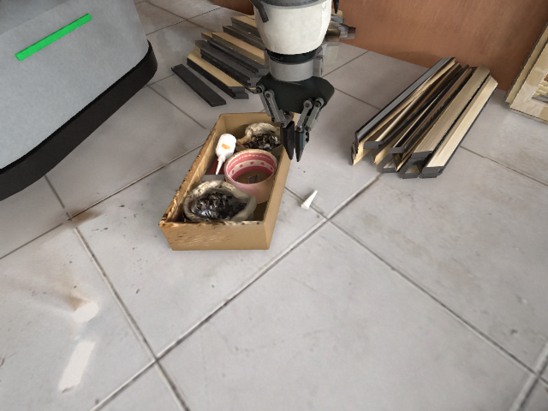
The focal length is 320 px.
**what depth is the long strip at (466, 95) at
[centimeters] Digits only.**
59.3

**Give me the depth of the long frame moulding at (370, 125). [centimeters] Digits only.**
55.6

**I'm checking: point (453, 74) further than 40 cm from the camera? Reply YES or NO.**
YES

**From this vantage point, how far off is point (202, 50) (centimeters)? Digits only.**
83.4

**Depth reading at point (498, 88) (centimeters)? Digits only.**
69.5

**Depth to point (440, 120), please. [centimeters] Digits only.**
55.2

